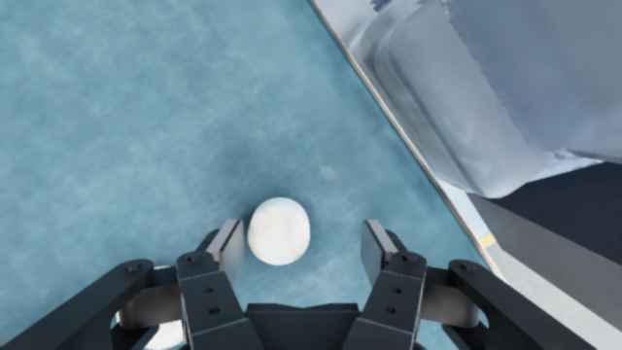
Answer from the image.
Q1. how much further forward from the fingertips to the surface at (287, 297)
Use m. Leave out the unit.
A1. 0.019

Q2. Do the fingers need to come up or go down in the wrist cam's view to aim at the surface at (287, 297)?
A2. down

Q3. Left/right offset of the surface at (287, 297) with respect to the end effector, in m? Leave out the unit. Positive means right.
A3. -0.009

Q4. 0.031 m forward along the gripper axis — would that still leave it short of the surface at (147, 228)? (yes/no)
A4. no

